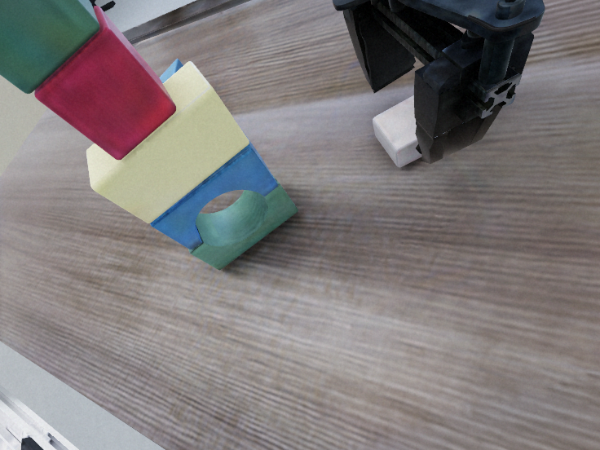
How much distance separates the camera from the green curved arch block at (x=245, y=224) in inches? The distance between the camera and the green curved arch block at (x=245, y=224) comes out to 6.8in.
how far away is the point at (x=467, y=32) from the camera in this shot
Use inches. Relative to the camera, the point at (x=467, y=32) sits at a depth of 3.6in.
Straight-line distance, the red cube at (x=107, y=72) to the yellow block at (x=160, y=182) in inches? The distance from the red cube at (x=107, y=72) to the yellow block at (x=160, y=182) is 1.6in.
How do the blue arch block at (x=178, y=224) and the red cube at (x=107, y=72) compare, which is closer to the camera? In the comparison between the blue arch block at (x=178, y=224) and the red cube at (x=107, y=72), the closer to the camera is the red cube.
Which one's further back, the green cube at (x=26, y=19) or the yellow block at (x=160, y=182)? Of the pair the green cube at (x=26, y=19) and the yellow block at (x=160, y=182), the one farther out is the yellow block.
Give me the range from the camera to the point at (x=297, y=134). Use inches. The point at (x=297, y=134) appears at a camera distance of 8.2in.
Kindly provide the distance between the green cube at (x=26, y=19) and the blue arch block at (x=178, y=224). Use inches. Between the green cube at (x=26, y=19) and the blue arch block at (x=178, y=224), the distance is 3.3in.
